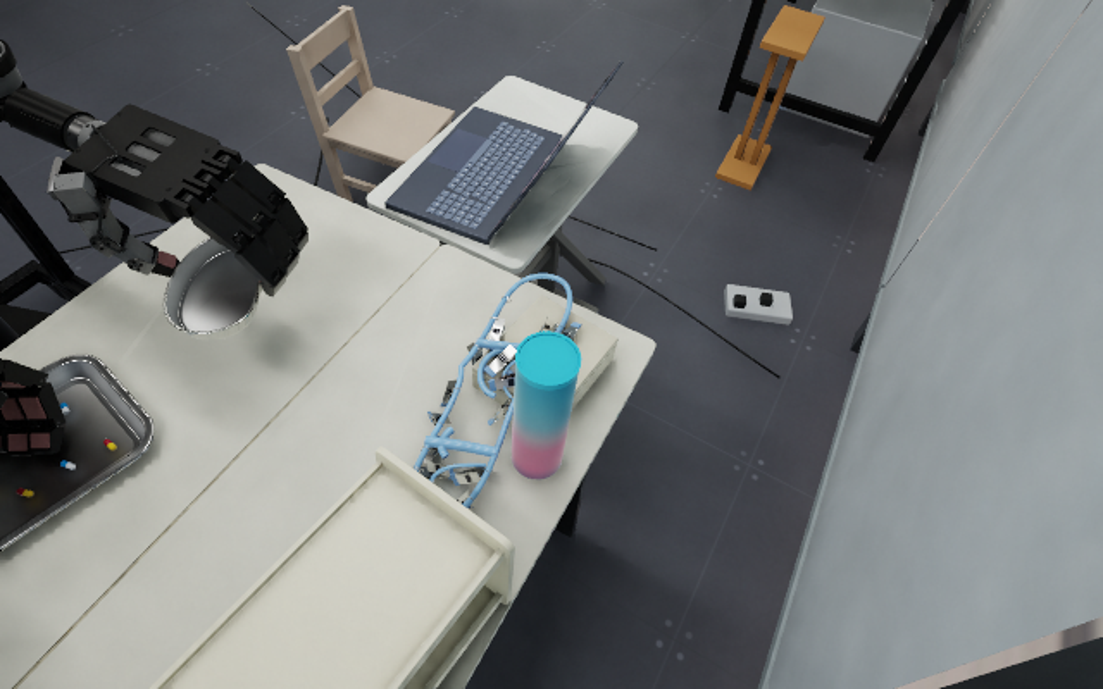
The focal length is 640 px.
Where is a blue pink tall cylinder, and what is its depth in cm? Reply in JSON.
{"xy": [547, 429], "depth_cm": 73.1}
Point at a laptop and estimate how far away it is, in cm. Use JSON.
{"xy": [455, 178], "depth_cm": 125.1}
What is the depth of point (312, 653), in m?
0.553
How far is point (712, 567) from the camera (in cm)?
151.8
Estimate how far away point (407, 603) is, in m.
0.583
